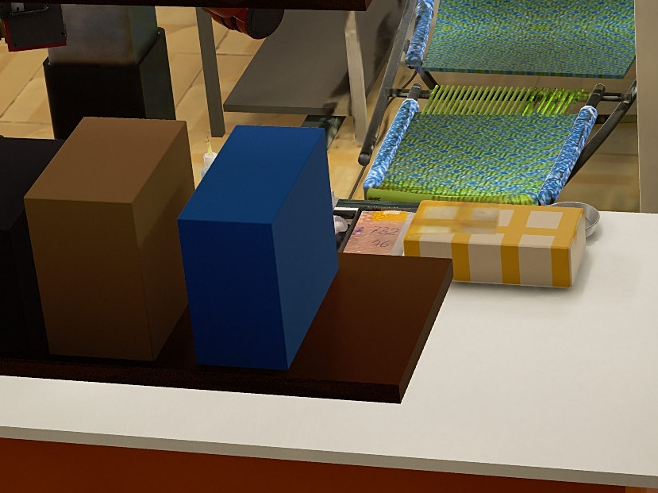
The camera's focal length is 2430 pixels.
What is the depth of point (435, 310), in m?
2.031
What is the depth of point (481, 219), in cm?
332.1
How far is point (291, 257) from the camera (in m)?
1.948
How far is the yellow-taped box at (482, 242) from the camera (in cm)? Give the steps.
Actual size ≈ 24.7 cm
Edges: (403, 239), (584, 248)
Size in the image = √((584 - 403)² + (248 - 239)²) = 181 px
Depth = focal length · actual size / size in the image = 2430 · 24.7 / 181 = 331.6 cm
